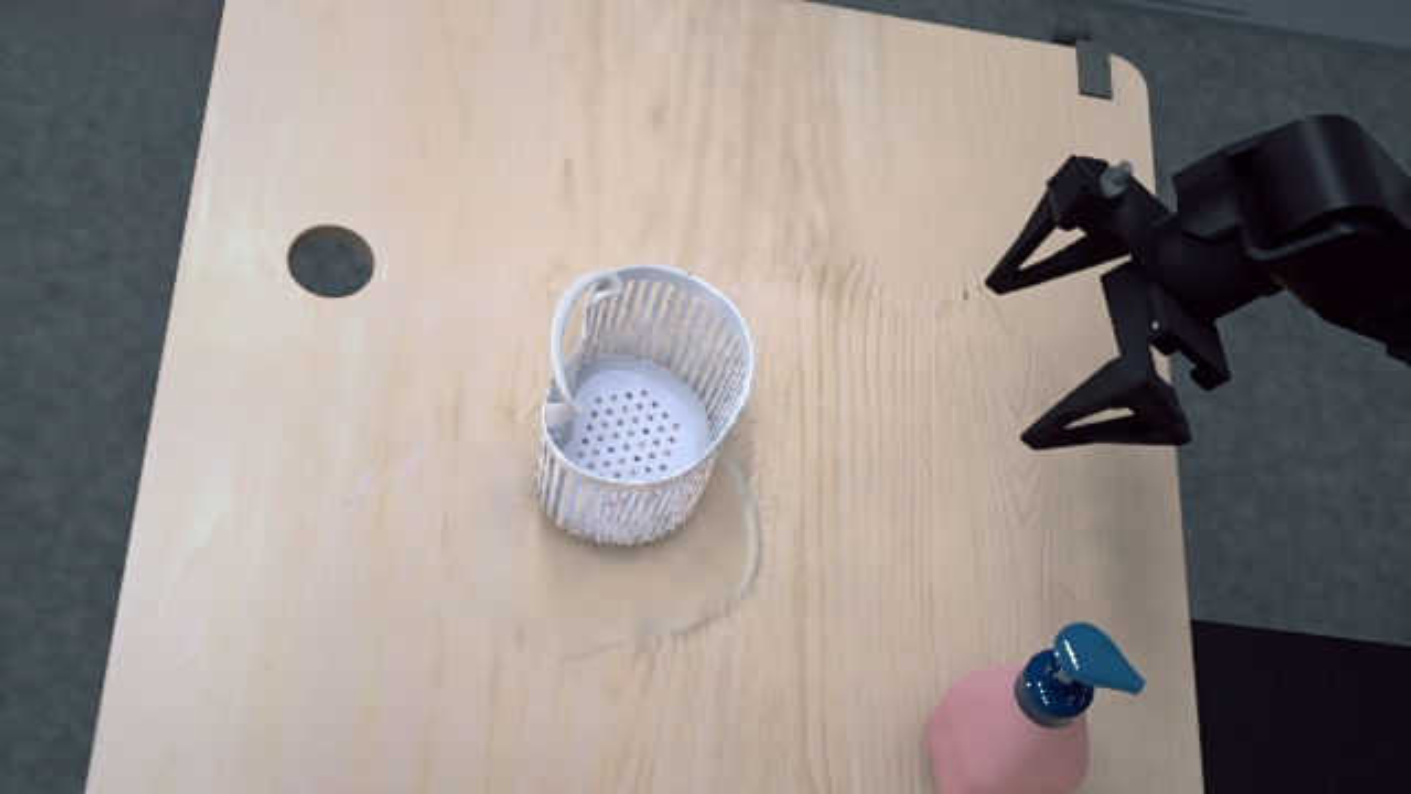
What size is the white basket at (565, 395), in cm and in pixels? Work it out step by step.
Actual size ~ 15.5 cm
Edges: (632, 544), (661, 264)
Apparent size = sqrt((661 - 632)**2 + (544 - 264)**2) = 281 px
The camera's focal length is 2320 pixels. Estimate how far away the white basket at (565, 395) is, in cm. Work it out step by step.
Distance = focal length * actual size / apparent size = 2320 * 15.5 / 281 = 128.0 cm
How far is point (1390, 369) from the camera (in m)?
2.253
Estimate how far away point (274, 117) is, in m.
1.388
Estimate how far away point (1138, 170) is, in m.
1.508
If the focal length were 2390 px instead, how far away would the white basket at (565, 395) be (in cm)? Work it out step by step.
Distance = focal length * actual size / apparent size = 2390 * 15.5 / 281 = 131.8 cm
